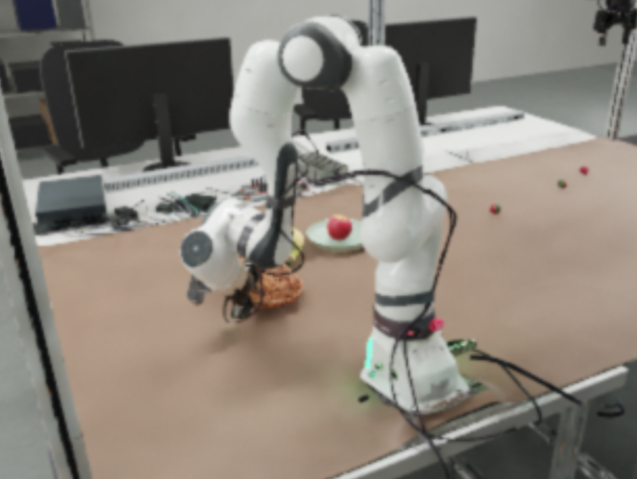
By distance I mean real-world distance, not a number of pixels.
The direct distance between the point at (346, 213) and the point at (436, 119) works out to 130cm.
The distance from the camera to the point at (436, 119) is 322cm.
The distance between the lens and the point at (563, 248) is 187cm.
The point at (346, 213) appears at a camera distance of 213cm.
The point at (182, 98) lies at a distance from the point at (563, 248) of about 149cm.
